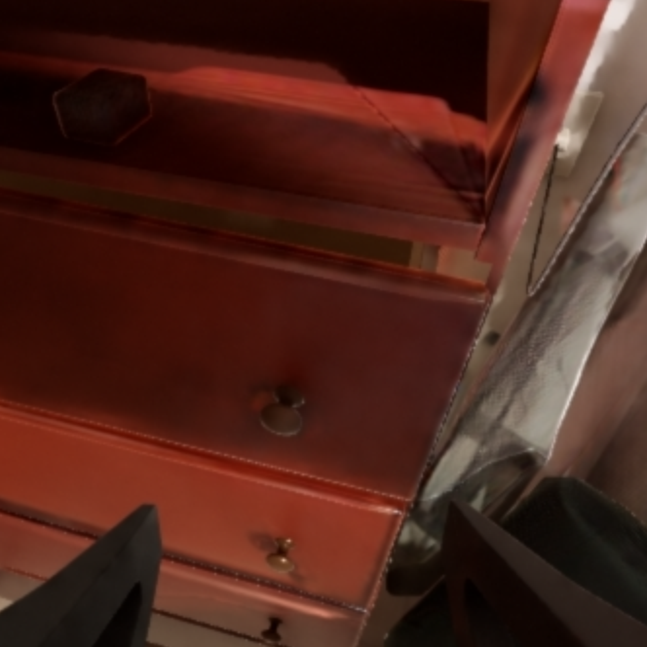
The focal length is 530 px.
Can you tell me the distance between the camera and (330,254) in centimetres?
28.1

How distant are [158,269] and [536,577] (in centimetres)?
26.4

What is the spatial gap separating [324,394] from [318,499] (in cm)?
13.6

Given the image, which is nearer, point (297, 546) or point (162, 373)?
point (162, 373)

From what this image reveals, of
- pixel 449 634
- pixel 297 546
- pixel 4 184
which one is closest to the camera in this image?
pixel 297 546

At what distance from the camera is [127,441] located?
442 millimetres

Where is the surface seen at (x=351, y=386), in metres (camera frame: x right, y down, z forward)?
(0.017, 0.041, 0.329)

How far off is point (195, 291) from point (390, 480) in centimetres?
20.2

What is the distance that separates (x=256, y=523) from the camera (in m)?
0.485

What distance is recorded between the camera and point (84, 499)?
0.536 meters

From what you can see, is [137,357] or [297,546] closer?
[137,357]

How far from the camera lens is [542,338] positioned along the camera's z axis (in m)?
0.586

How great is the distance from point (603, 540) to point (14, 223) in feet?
1.908

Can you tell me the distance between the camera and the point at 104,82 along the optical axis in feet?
0.937

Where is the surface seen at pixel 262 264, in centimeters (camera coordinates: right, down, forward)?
(-3.3, -2.9, 27.9)

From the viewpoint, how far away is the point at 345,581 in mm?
529

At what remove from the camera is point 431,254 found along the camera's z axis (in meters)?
0.319
